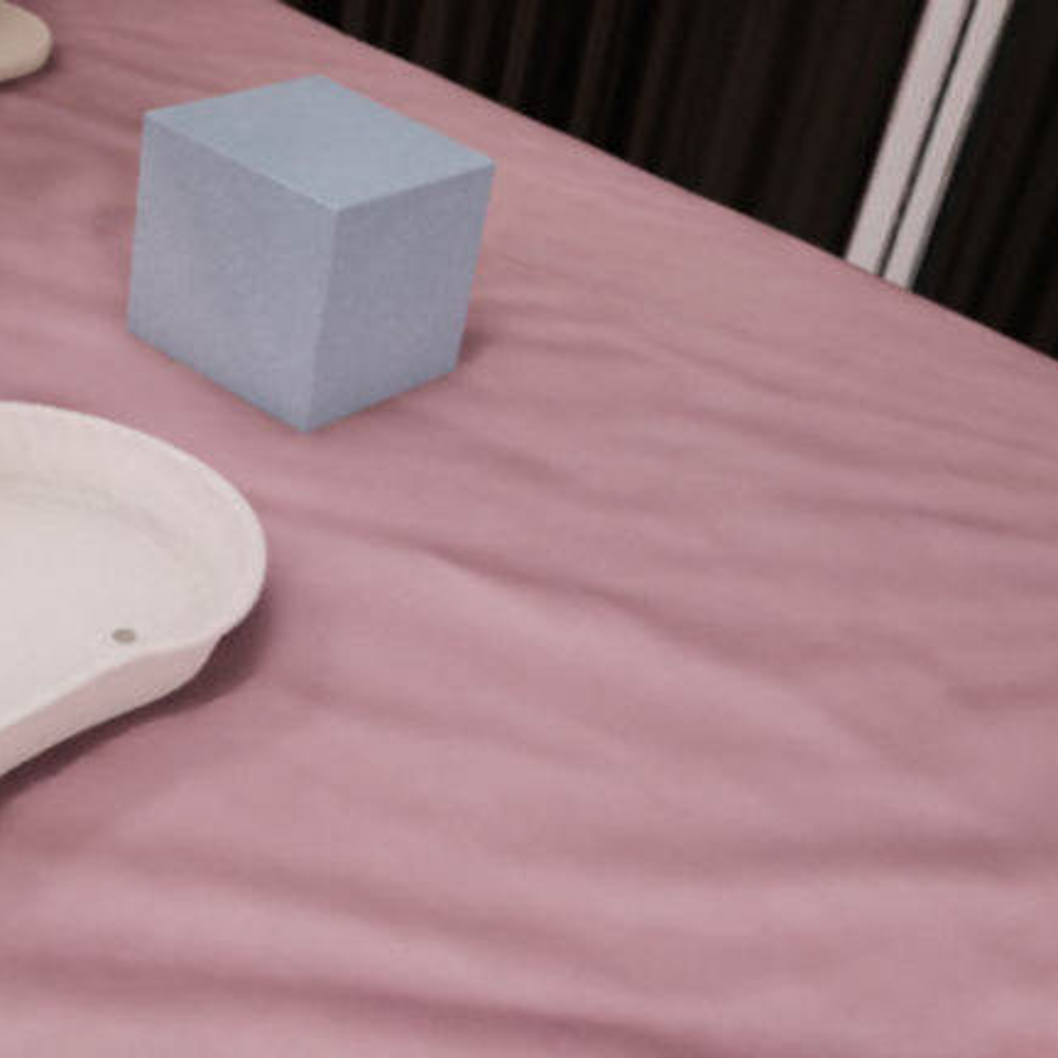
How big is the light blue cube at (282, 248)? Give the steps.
Actual span ≈ 9.8 cm
Edges: (135, 219), (472, 286)
Apparent span = √((472 - 135)² + (286 - 219)²) = 344 px
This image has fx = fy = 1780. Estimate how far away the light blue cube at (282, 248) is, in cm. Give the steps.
Distance = focal length · actual span / apparent span = 1780 · 9.8 / 344 = 50.7 cm
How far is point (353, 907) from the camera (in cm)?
34.9
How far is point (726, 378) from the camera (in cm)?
57.1
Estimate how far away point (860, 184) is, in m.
1.147
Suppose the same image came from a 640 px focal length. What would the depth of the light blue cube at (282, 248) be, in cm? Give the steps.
Distance = focal length · actual span / apparent span = 640 · 9.8 / 344 = 18.2 cm
